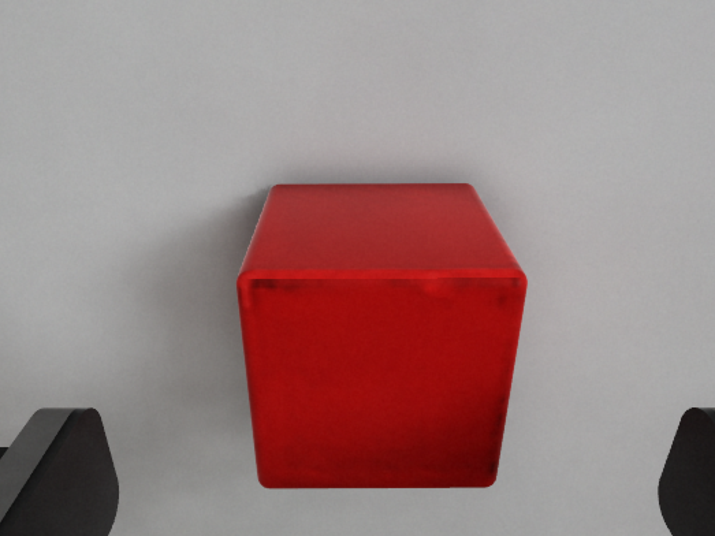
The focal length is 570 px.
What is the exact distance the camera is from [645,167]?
13.0 cm

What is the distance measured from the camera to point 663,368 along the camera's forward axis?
0.511 feet

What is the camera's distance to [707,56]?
120mm

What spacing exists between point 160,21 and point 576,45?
8.4 centimetres

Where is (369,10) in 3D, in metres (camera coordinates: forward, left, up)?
(0.115, -0.002, 0.051)

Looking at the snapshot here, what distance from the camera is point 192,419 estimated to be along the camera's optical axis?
16.2 centimetres

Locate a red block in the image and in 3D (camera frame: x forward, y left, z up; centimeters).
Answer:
[382,356], at (9.5, -0.4, -1.5)

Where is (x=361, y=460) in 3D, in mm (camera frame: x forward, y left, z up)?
(106, -1, -36)

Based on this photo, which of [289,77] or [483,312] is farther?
[289,77]

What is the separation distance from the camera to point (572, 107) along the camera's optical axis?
124mm

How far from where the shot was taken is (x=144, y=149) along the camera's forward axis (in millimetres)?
127

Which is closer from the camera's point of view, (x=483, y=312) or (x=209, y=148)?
(x=483, y=312)

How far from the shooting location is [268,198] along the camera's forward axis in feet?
0.40

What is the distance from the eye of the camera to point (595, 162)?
0.426 feet

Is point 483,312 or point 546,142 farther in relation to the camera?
point 546,142

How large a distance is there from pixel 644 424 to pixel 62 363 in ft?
0.54

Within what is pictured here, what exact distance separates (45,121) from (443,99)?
0.09 metres

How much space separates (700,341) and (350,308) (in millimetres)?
111
